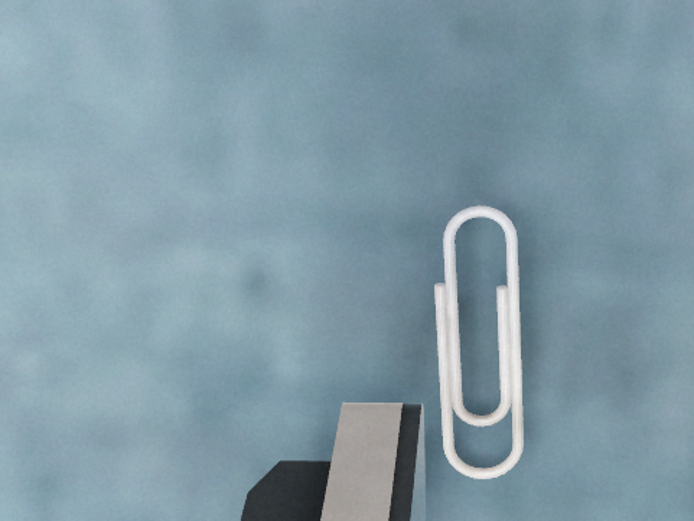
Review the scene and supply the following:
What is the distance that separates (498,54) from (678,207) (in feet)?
0.07

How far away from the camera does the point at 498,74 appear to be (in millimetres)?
150

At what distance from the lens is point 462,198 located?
0.15 meters

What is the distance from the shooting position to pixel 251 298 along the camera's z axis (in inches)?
6.32

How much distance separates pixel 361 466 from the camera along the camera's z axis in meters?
0.14

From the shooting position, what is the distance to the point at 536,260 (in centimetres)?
15.7

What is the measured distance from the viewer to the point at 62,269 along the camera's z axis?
16.0cm

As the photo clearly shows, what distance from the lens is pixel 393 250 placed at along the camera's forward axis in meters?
0.16

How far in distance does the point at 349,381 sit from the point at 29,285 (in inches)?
1.20

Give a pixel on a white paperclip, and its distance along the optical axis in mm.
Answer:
(447, 357), 161 mm

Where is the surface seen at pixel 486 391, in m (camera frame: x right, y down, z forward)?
(0.013, 0.012, 0.163)

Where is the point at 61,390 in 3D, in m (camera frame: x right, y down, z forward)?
(-0.027, 0.012, 0.166)

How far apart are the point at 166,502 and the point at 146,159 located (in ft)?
0.12

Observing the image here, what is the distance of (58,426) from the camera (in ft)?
0.55
